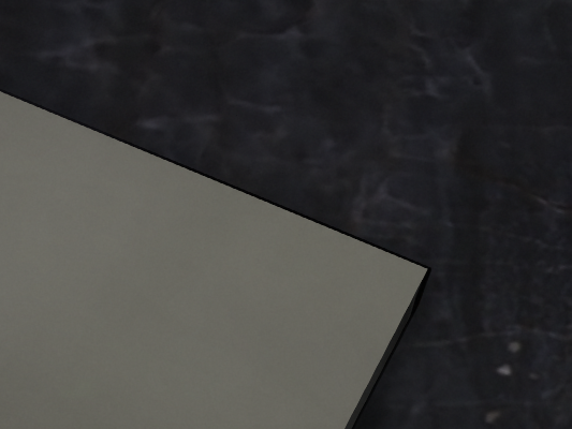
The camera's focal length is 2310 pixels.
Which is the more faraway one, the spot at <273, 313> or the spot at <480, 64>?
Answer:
the spot at <480, 64>
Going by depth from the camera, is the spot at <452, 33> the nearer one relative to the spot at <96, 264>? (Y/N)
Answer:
N
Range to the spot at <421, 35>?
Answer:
57.8 cm
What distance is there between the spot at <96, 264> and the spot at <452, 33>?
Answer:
13.3 cm
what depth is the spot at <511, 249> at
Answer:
53.6 cm
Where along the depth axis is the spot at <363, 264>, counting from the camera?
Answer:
49.2 cm
